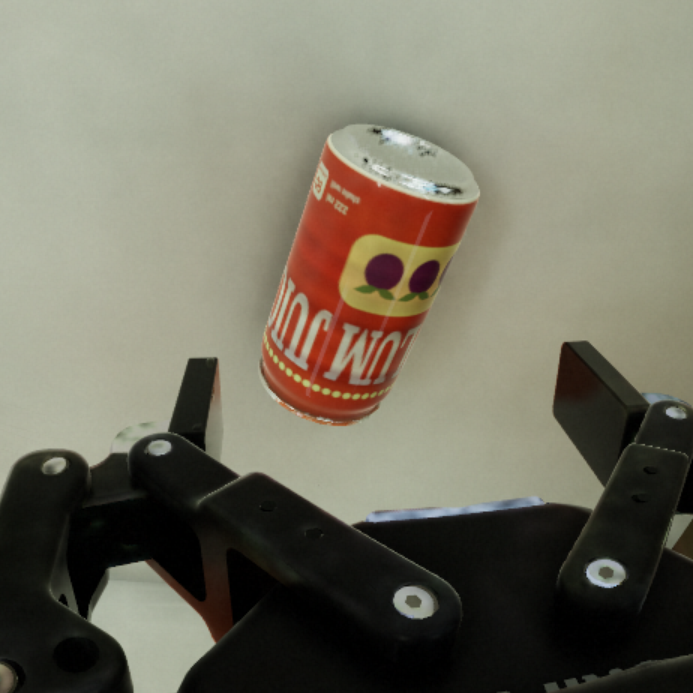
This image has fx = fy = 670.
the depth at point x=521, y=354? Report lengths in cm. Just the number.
32.2
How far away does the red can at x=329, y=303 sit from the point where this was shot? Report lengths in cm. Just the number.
22.7
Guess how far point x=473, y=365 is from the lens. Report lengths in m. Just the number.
0.323
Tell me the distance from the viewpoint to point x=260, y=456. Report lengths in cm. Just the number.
34.5
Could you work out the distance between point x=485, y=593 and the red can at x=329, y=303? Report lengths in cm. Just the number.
15.1
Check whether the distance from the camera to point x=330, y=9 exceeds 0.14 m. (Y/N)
Y
